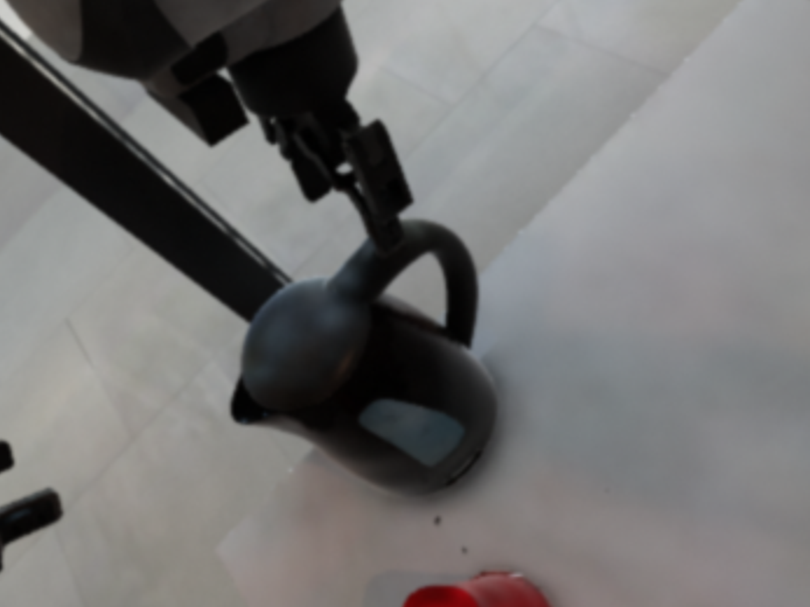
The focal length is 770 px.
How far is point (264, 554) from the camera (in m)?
0.751
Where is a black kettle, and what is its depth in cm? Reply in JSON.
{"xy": [355, 342], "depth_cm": 55.2}
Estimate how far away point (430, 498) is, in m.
0.693
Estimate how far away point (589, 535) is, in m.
0.611
